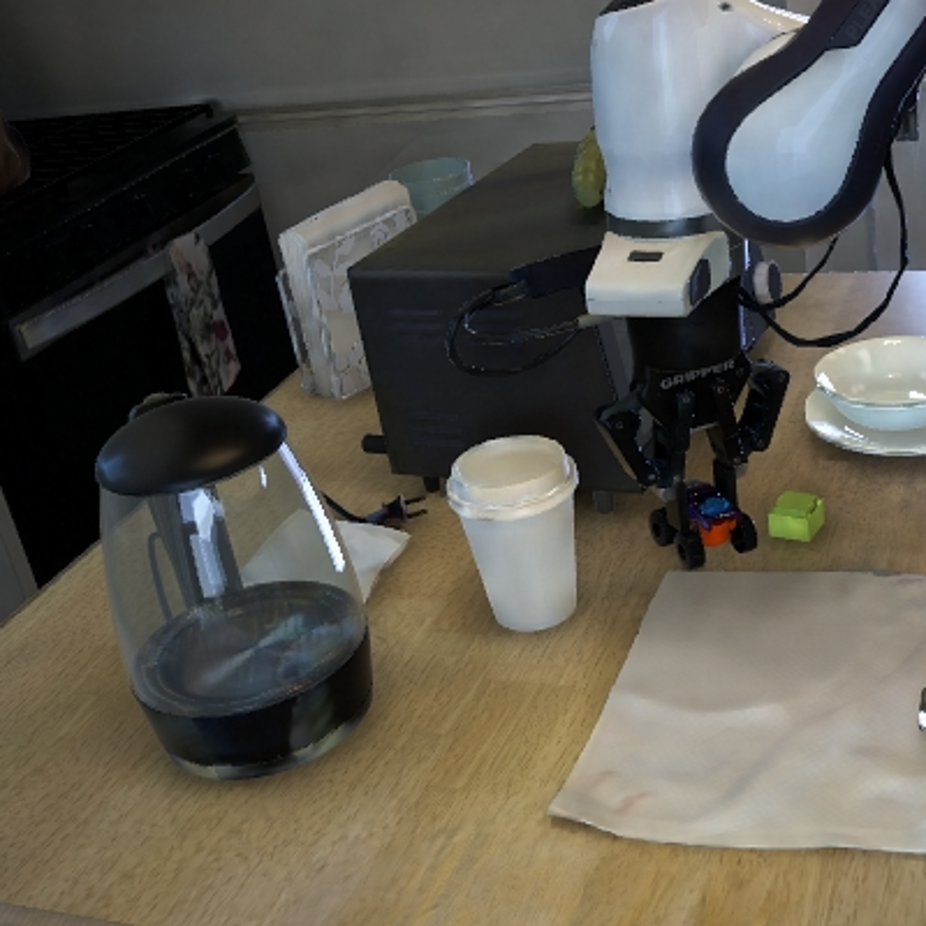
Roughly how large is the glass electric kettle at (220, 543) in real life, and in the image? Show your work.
Actual span ≈ 23.0 cm
Opposite edges: (183, 393), (274, 756)
Span in pixels = sqrt((274 - 183)^2 + (756 - 393)^2) = 374 px
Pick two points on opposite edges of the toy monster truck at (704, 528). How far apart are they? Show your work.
Actual span ≈ 5.3 cm
Opposite edges: (678, 559), (727, 502)
Span in pixels = sqrt((727 - 678)^2 + (559 - 502)^2) = 75 px
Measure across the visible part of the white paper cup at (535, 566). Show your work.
Actual span ≈ 6.4 cm
Opposite edges: (481, 575), (573, 560)
Span in pixels = sqrt((573 - 481)^2 + (575 - 560)^2) = 93 px
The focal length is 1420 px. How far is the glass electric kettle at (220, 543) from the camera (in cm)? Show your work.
Depth = focal length * actual span / span in pixels = 1420 * 23.0 / 374 = 87.3 cm
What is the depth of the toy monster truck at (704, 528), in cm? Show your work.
Depth = focal length * actual span / span in pixels = 1420 * 5.3 / 75 = 100.3 cm
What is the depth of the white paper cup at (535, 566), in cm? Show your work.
Depth = focal length * actual span / span in pixels = 1420 * 6.4 / 93 = 97.7 cm
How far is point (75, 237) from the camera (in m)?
2.33
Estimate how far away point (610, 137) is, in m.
0.84
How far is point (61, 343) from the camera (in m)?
2.30
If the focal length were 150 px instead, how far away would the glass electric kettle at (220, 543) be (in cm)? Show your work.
Depth = focal length * actual span / span in pixels = 150 * 23.0 / 374 = 9.2 cm
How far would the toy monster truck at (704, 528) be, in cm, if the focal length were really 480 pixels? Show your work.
Depth = focal length * actual span / span in pixels = 480 * 5.3 / 75 = 33.9 cm
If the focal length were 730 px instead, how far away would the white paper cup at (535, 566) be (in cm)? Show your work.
Depth = focal length * actual span / span in pixels = 730 * 6.4 / 93 = 50.2 cm
